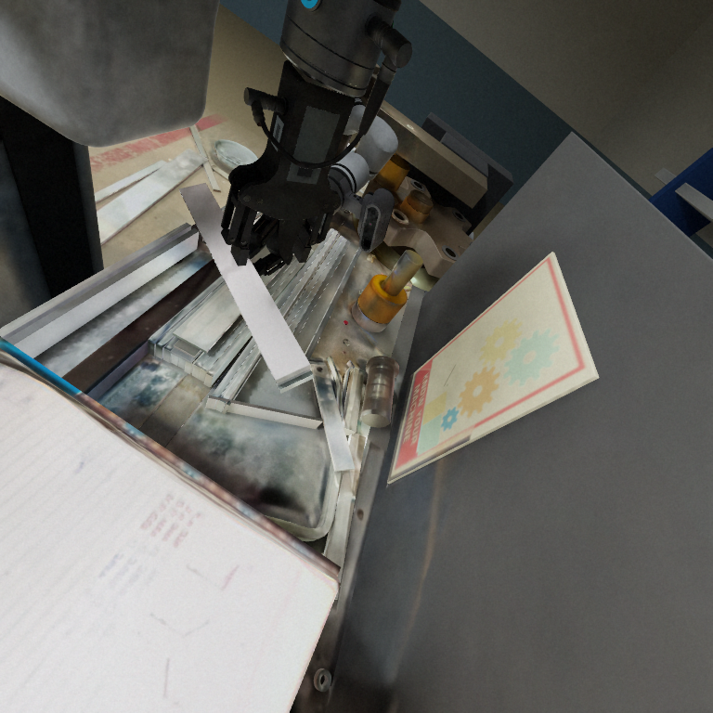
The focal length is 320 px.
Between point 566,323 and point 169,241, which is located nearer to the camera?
point 566,323

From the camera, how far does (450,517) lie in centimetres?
30.4

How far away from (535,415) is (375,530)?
25.8 centimetres

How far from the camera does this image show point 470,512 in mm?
285

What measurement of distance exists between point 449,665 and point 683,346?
0.864ft

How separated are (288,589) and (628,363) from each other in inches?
11.47

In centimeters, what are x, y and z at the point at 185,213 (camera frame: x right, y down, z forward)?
(-92.6, -77.1, 173.4)

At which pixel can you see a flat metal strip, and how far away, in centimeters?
(213, 313), 45.9 centimeters

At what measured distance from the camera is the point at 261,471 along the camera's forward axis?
0.413 meters

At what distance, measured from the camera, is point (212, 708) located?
0.603ft

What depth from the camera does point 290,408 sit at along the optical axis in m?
0.482

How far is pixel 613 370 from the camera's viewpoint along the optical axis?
0.767 feet

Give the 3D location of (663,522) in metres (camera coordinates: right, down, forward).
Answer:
(0.156, 0.084, 0.163)

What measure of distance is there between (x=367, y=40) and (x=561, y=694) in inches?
14.01

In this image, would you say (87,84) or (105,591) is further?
(87,84)

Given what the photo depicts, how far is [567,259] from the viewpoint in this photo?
1.171 feet

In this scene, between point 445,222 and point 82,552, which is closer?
point 82,552

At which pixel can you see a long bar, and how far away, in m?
(307, 273), 0.630 m

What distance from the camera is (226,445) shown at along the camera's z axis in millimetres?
411
